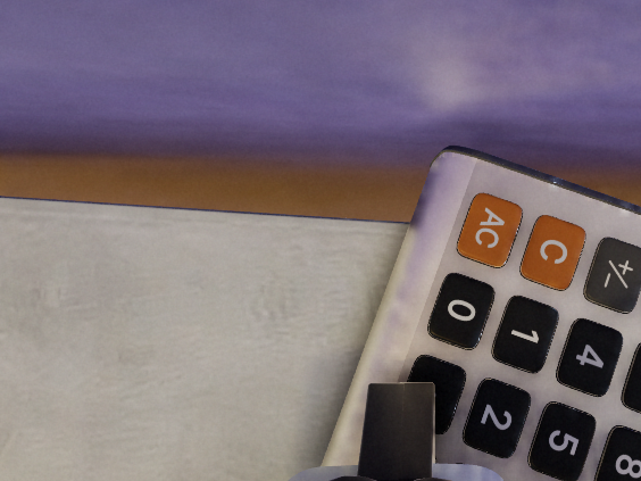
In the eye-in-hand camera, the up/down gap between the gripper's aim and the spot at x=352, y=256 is 2.5 centimetres up.
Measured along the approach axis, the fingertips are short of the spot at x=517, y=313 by 1.3 centimetres.
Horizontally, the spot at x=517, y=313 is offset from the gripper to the right.
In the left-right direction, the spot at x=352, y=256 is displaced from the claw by 1.1 centimetres to the left.
